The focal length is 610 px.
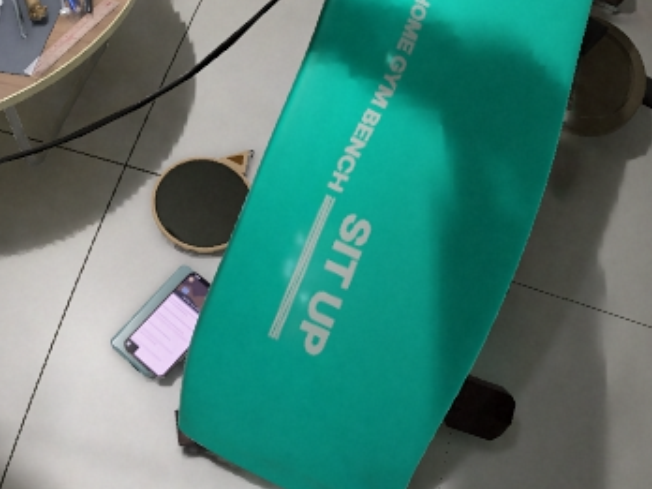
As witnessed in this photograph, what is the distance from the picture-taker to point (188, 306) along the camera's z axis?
0.844m

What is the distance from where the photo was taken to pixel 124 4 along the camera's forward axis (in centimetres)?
72.1

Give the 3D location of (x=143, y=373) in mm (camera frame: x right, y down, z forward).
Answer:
(-250, 181, 803)

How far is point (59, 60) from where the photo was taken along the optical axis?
0.667 m

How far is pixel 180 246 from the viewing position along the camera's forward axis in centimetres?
89.0

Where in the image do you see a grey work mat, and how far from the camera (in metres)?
[17,53], 0.659 metres

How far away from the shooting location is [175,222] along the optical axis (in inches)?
35.41

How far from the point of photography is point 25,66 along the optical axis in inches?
25.71

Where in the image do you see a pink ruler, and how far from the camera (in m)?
[111, 4], 0.714 m

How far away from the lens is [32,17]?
66.9 cm

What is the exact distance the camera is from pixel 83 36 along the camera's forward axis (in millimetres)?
687
